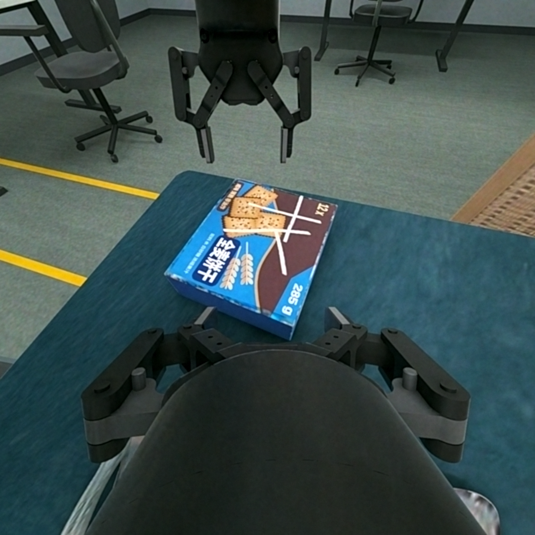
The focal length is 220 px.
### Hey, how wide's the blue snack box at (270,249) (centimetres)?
About 14.2 cm

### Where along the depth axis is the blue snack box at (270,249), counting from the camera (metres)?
About 0.244 m

